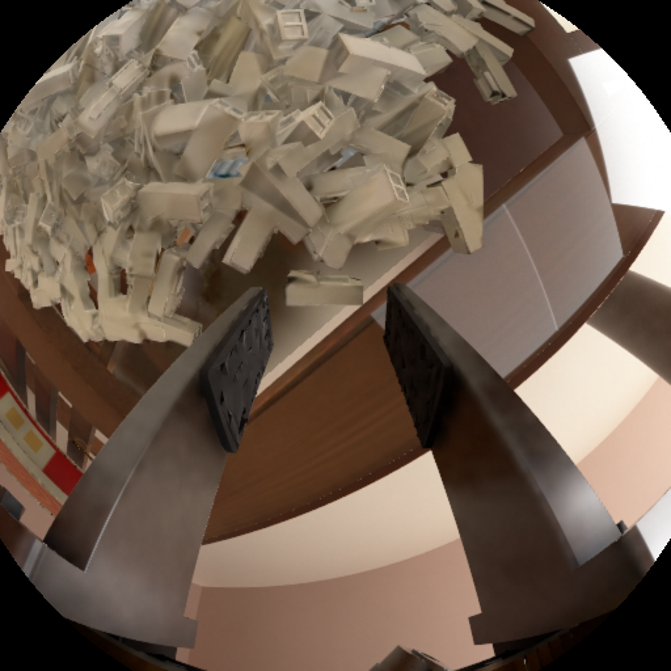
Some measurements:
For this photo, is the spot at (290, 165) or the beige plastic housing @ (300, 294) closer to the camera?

In this photo, of the spot at (290, 165) and the beige plastic housing @ (300, 294), the one closer to the camera is the spot at (290, 165).

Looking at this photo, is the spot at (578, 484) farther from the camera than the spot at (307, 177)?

Nope.

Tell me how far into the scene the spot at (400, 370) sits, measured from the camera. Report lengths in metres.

Along the camera's viewing axis, the spot at (400, 370) is 0.074 m out.

